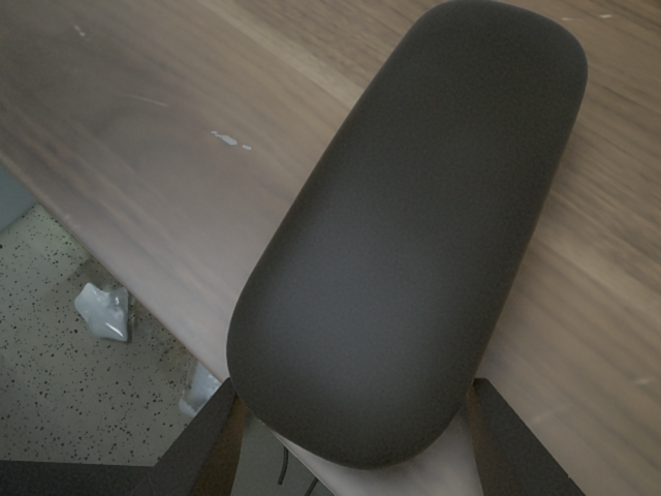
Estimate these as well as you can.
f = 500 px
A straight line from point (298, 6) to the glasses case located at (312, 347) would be seven inches long.
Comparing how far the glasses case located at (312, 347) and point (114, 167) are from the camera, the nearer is the glasses case located at (312, 347).
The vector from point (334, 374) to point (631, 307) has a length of four inches.
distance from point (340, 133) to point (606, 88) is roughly five inches
